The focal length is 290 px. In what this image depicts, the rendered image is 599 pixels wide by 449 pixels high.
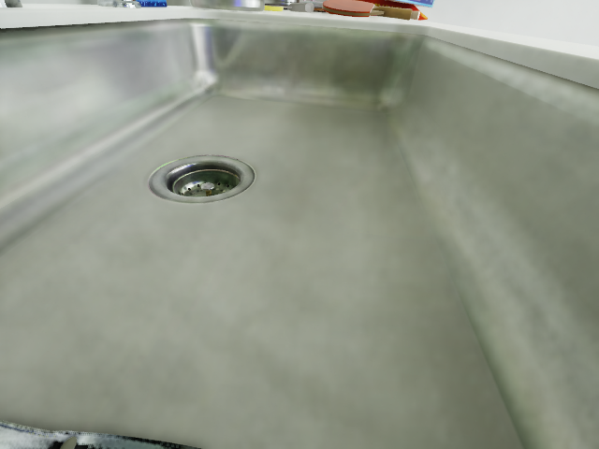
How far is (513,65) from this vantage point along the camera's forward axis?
0.248m

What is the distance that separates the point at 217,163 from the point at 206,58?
1.087 ft

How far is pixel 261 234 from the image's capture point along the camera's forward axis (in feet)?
0.845

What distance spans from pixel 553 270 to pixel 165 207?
1.002ft

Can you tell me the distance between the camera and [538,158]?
19.7 cm

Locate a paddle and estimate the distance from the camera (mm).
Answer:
(341,6), 787 mm

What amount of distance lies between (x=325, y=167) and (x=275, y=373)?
0.265 metres

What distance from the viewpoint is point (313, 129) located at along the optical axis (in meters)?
0.478

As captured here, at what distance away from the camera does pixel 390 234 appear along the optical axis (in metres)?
0.266

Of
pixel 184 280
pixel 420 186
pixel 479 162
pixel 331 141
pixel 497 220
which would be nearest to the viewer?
pixel 184 280

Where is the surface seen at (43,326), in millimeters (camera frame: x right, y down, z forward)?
(-151, 61, 173)

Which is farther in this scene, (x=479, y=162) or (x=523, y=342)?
(x=479, y=162)

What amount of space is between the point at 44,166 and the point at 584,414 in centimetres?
42.6

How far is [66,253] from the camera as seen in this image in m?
0.224

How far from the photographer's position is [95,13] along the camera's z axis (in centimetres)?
33.2

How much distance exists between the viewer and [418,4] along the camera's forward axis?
111.5 cm

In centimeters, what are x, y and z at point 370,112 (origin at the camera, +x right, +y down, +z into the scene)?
(13.8, -21.9, 57.3)

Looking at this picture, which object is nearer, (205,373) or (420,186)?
(205,373)
